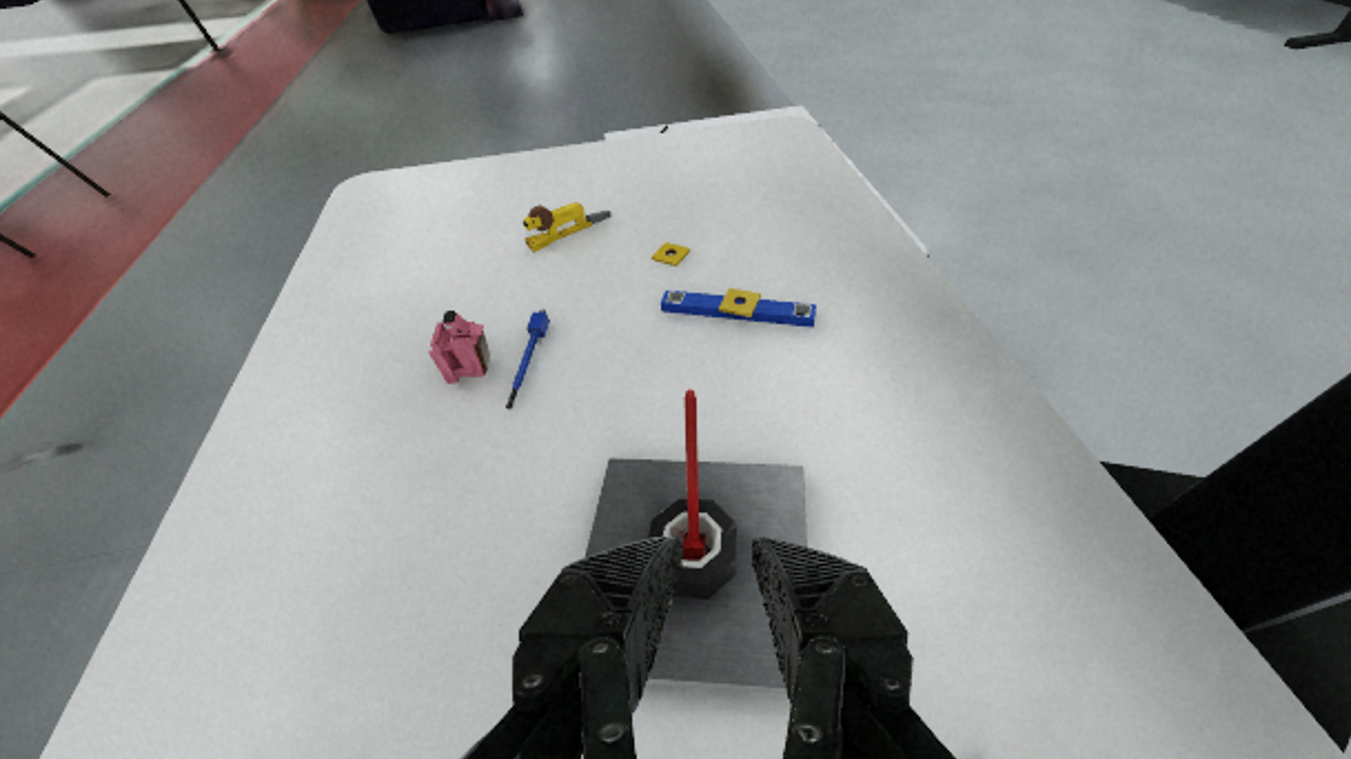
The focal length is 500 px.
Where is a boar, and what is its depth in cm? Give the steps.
Position in the image: (460, 342)
Endpoints: (448, 310), (465, 377)
Span in the image = sqrt((465 - 448)**2 + (377 - 310)**2) = 69 px
Physical span ~ 5.4 cm
Depth = focal length * physical span / span in the image = 500 * 5.4 / 69 = 39.1 cm
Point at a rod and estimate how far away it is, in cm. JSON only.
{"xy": [693, 533], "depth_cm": 26.5}
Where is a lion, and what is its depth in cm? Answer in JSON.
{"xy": [533, 243], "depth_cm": 49.2}
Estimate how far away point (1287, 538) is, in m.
0.52
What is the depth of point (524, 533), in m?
0.31
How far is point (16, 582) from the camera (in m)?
1.14
